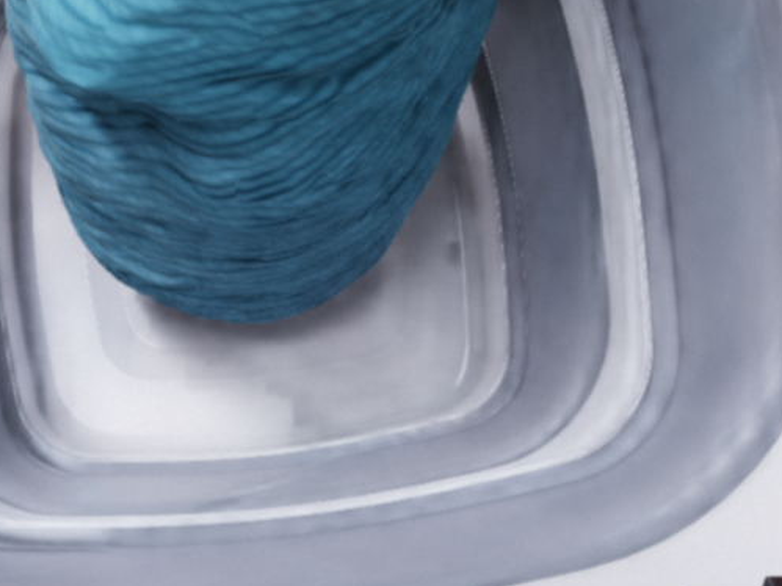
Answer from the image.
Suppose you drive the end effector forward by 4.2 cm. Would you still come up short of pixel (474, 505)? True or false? True
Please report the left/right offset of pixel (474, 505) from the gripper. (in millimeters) right by 50
